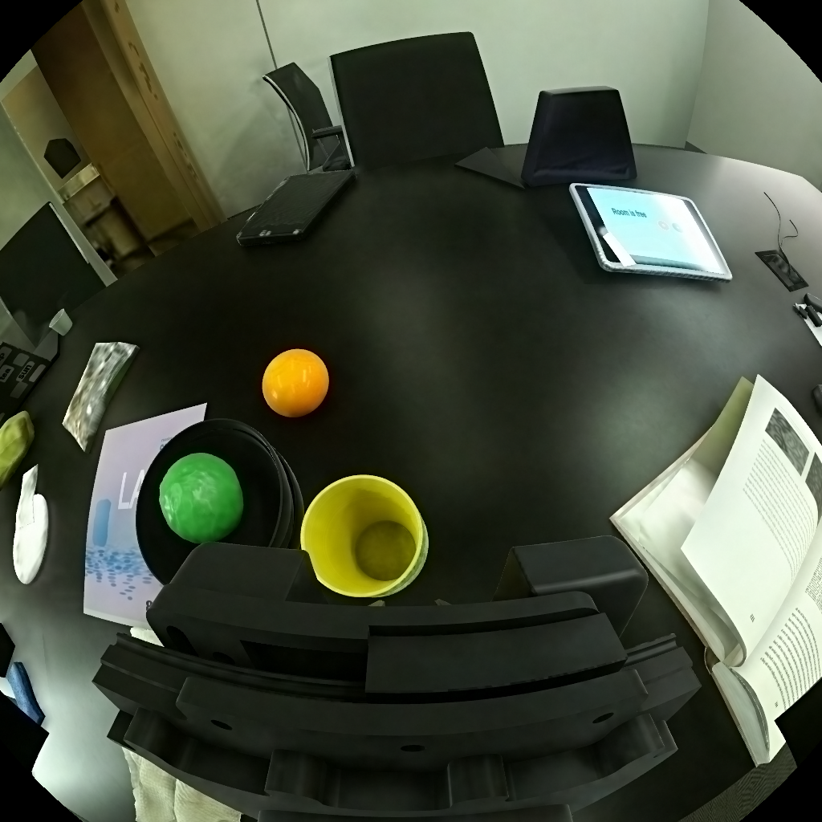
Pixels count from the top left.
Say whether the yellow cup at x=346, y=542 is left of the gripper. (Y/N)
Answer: Y.
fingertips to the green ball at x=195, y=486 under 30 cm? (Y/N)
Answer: Y.
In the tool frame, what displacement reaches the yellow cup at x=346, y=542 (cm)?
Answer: left by 4.8; down by 5.5; forward by 11.4
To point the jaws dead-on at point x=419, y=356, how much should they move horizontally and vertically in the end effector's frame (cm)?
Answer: right by 1.6; up by 5.3
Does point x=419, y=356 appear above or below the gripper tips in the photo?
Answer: Above.
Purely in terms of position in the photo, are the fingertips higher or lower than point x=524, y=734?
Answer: Higher.
